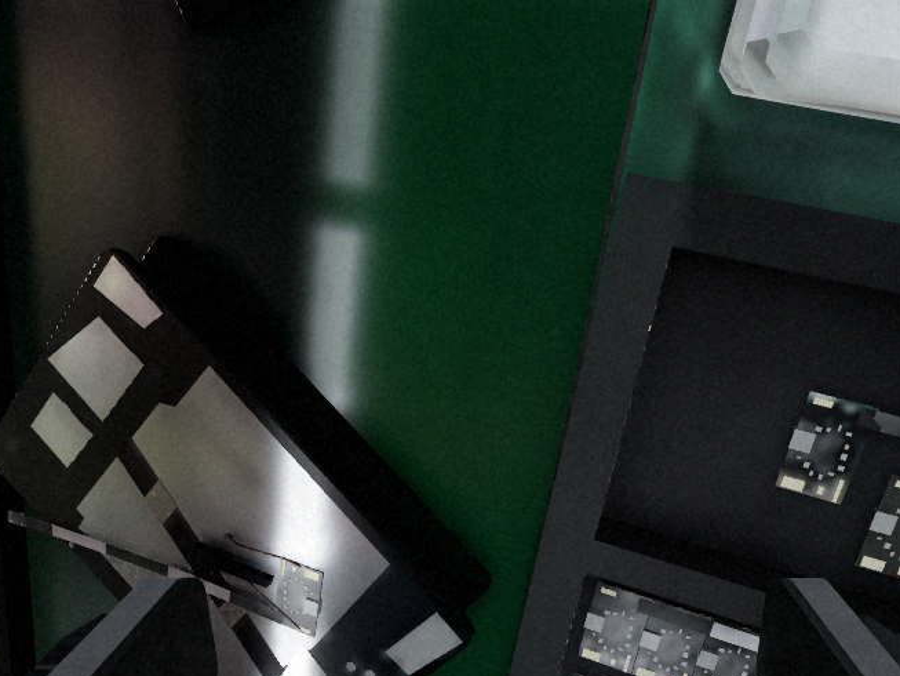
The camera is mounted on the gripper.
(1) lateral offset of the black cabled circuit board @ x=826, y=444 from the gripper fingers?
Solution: I need to move sideways to line up with the black cabled circuit board @ x=826, y=444, and the move is 11.1 cm to the right.
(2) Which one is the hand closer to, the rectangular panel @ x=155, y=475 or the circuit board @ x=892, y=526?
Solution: When the rectangular panel @ x=155, y=475 and the circuit board @ x=892, y=526 are compared by distance to the fingertips, the closer is the circuit board.
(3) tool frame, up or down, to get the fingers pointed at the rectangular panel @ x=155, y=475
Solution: To aim directly at the rectangular panel @ x=155, y=475, the end effector must shift, in its own frame, down.
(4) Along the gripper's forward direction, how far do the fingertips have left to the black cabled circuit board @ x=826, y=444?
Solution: The along-axis distance from the fingertips to the black cabled circuit board @ x=826, y=444 works out to 11.1 cm.
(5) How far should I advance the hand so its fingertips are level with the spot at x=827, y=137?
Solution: Along the gripper's pointing direction, the spot at x=827, y=137 lies ahead of the fingertips by 12.8 cm.
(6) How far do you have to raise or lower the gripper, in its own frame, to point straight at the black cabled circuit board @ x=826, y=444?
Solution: The up/down move of the end effector in its own frame that lines it up with the black cabled circuit board @ x=826, y=444 is 1.5 cm down.
